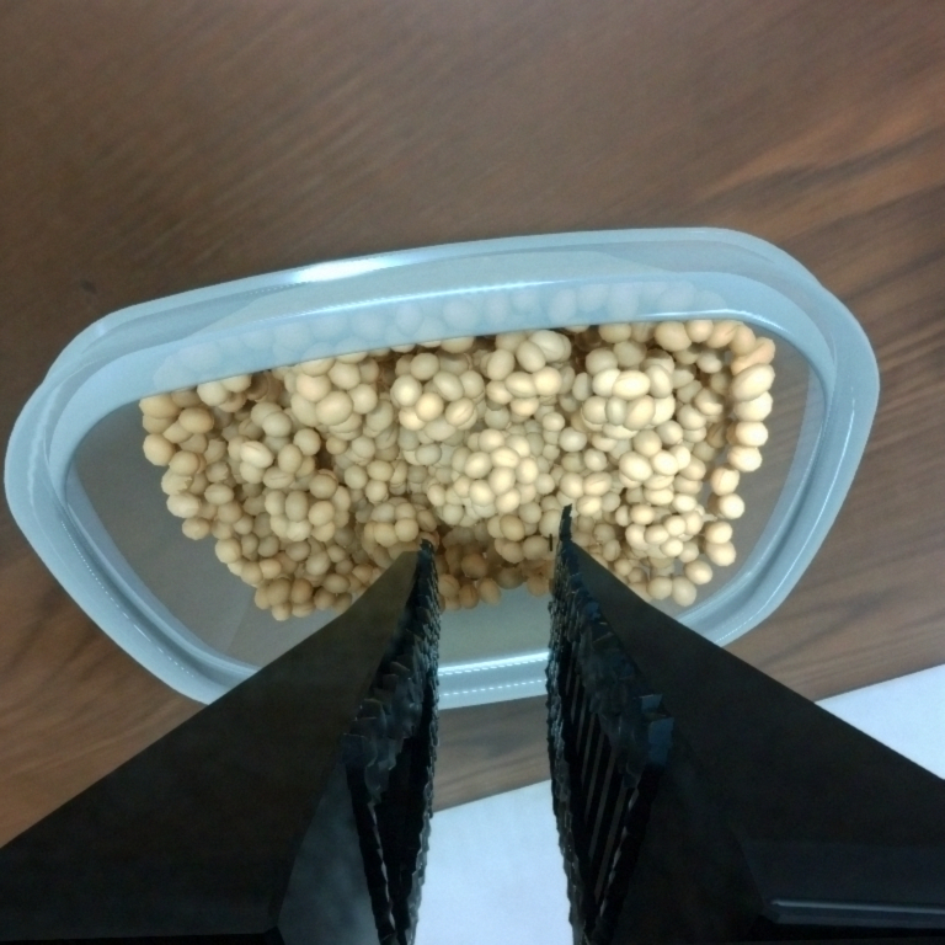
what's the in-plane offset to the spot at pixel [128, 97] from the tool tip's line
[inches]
left by 3.1 inches; up by 3.4 inches
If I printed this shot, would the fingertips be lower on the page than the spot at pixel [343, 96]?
yes
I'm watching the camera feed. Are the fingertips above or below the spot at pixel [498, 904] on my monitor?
above
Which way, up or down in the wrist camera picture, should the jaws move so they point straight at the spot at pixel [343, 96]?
up
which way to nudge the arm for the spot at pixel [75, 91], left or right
left
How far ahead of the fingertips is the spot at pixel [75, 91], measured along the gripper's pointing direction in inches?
2.2 inches
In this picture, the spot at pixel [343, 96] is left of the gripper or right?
left
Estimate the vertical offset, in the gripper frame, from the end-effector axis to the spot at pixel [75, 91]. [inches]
up by 3.5 inches
